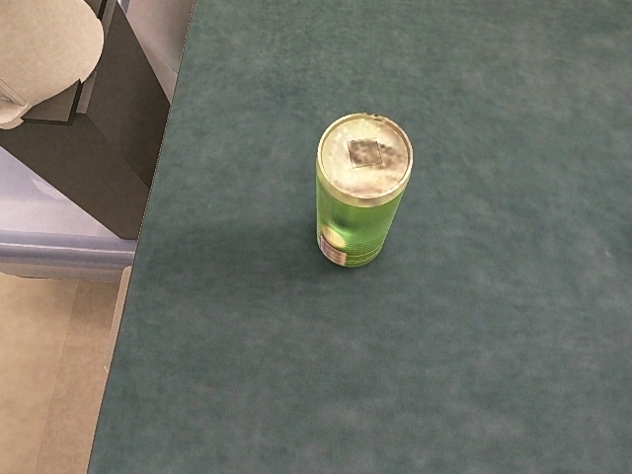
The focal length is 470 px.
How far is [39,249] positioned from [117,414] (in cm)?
63.3

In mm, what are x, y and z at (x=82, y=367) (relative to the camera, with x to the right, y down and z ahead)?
(-549, 308, 1099)

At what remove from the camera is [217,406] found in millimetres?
367

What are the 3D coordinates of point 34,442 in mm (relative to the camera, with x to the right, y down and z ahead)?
(-633, 462, 1048)

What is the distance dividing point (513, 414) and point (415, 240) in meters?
0.16

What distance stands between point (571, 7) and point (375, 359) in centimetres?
42.0

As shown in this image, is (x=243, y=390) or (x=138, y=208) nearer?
(x=243, y=390)

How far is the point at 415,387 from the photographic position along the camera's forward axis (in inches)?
14.64

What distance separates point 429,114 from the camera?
449 mm

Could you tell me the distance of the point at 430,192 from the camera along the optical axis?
16.70 inches

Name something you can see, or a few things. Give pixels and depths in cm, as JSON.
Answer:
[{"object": "green drink can", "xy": [371, 156], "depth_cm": 27.7}]

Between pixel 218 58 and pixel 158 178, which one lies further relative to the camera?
pixel 218 58

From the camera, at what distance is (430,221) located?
1.362ft

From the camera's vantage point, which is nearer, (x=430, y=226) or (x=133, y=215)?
(x=430, y=226)

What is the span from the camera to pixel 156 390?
0.37 m

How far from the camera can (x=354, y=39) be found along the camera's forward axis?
0.48 metres

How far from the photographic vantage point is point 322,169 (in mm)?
273
